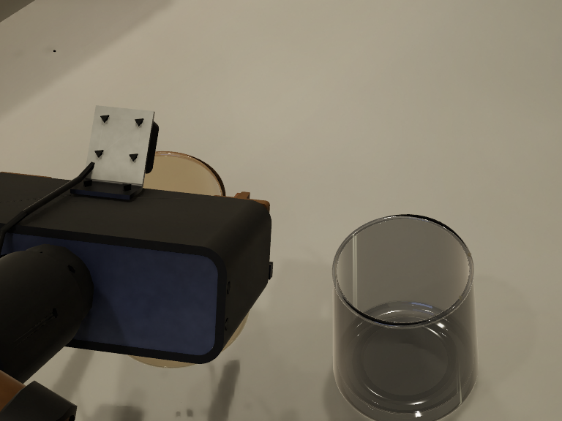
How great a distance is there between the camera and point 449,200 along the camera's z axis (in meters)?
0.886

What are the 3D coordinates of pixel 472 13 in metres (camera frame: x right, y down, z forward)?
(0.126, -0.130, 0.988)

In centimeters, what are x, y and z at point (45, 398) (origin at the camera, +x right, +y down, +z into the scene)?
(-7.3, 5.9, 46.9)

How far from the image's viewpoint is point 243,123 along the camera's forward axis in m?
0.940

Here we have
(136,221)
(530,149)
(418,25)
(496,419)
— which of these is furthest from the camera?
(418,25)

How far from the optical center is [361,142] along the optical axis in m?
0.922

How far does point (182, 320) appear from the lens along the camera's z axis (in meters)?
0.595

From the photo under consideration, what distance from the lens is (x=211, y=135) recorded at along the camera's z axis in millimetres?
936

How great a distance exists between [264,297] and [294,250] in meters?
0.037

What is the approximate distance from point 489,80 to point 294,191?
14.9 centimetres

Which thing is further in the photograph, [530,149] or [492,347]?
[530,149]

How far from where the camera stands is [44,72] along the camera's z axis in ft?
3.229

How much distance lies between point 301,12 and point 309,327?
0.258 meters

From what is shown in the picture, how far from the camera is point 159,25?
3.296ft

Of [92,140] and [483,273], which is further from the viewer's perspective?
[483,273]

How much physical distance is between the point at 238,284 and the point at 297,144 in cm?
32.4

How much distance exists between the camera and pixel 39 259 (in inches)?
22.49
